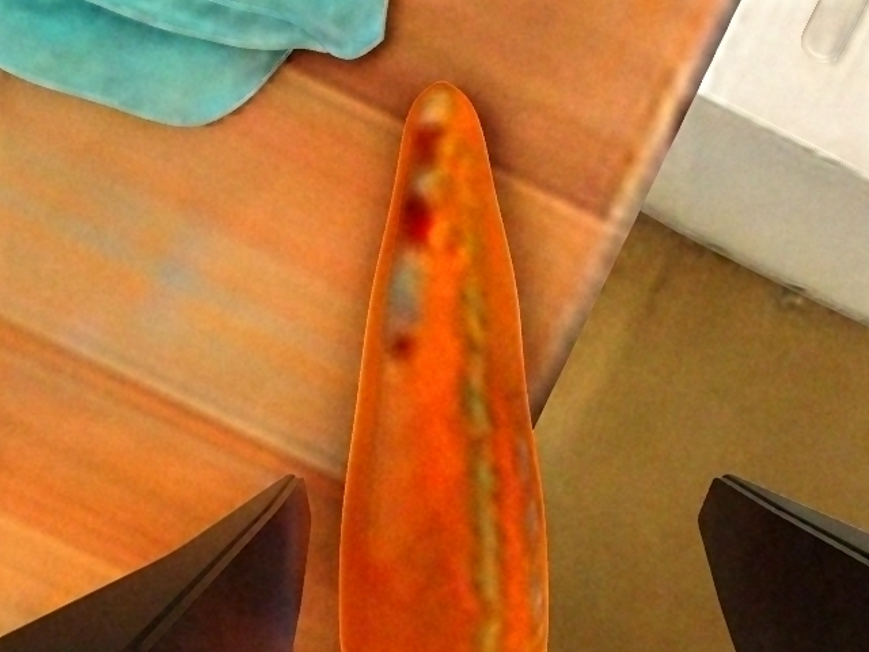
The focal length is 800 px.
Is the gripper pointing at the surface at (865, 156) tightly enough, meaning within 5 cm? True or false? false
Gripper pointing at the surface at (350, 395) with under 1.1 cm of offset from its axis? True or false? false
Relative to my fingertips, how far to the side is the surface at (568, 596)? In cm, please. A rough figure will do. Answer in a sentence. For the fingers to line up with the surface at (568, 596), the hand should shift 3 cm right.
Estimate how far from the lens the surface at (350, 395) is. In cm, please. A rough figure will do. Answer in a sentence. From the viewpoint of this photo, the surface at (350, 395) is 14 cm away.
How far forward, along the gripper's axis, is the surface at (568, 596) from the tips of the jaws? In cm, please. A rough figure will do. Answer in a sentence. The forward distance from the fingertips along the gripper's pointing direction to the surface at (568, 596) is 5 cm.
